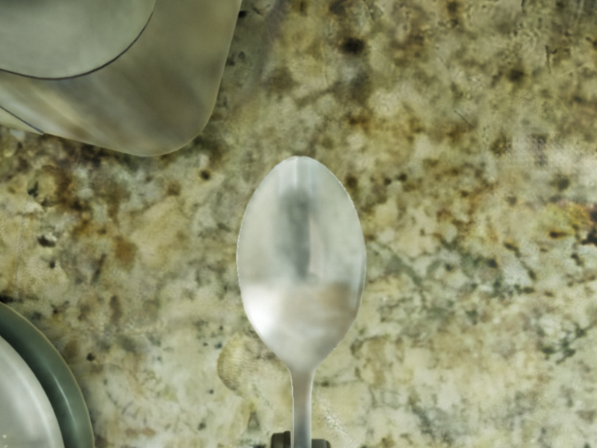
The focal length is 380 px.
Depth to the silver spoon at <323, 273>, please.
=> 12.6 centimetres
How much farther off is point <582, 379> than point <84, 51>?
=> 7.3 centimetres
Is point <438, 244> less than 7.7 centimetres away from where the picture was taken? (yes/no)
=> no
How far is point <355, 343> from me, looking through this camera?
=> 17.7 centimetres
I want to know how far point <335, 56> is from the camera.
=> 18.6 centimetres
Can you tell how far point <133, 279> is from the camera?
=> 18.2 centimetres
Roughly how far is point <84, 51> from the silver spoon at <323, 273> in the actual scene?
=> 9.1 centimetres
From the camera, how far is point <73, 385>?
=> 17.0 centimetres
